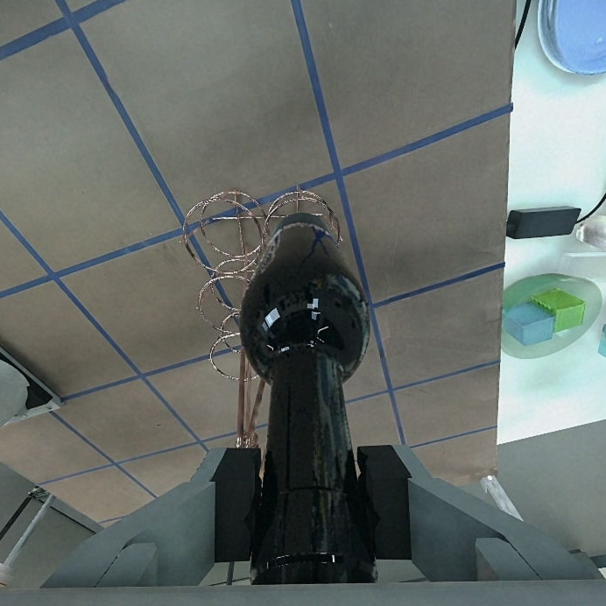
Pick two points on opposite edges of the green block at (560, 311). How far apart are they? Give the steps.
True size: about 8.8 cm
Edge pixels: (553, 288), (566, 329)
Size in pixels = sqrt((566 - 553)^2 + (329 - 288)^2) = 43 px
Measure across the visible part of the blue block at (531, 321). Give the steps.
True size: about 8.5 cm
Edge pixels: (519, 342), (540, 307)
Size in pixels = sqrt((540 - 519)^2 + (342 - 307)^2) = 41 px
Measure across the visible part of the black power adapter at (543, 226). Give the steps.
True size: about 5.6 cm
Edge pixels: (542, 207), (544, 237)
Size in pixels = sqrt((544 - 542)^2 + (237 - 207)^2) = 30 px
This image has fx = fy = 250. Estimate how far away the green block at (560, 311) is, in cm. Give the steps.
Depth = focal length * true size / size in pixels = 250 * 8.8 / 43 = 51.2 cm
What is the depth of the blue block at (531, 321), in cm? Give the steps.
Depth = focal length * true size / size in pixels = 250 * 8.5 / 41 = 51.8 cm
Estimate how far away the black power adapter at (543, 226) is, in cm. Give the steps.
Depth = focal length * true size / size in pixels = 250 * 5.6 / 30 = 46.7 cm
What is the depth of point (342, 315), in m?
0.108
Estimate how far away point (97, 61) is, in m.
0.294
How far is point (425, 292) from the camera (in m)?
0.456
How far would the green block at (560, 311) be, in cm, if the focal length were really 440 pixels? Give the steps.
Depth = focal length * true size / size in pixels = 440 * 8.8 / 43 = 90.0 cm
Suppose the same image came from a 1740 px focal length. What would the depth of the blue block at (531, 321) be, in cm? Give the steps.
Depth = focal length * true size / size in pixels = 1740 * 8.5 / 41 = 360.7 cm
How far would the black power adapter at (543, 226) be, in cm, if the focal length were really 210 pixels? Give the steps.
Depth = focal length * true size / size in pixels = 210 * 5.6 / 30 = 39.2 cm
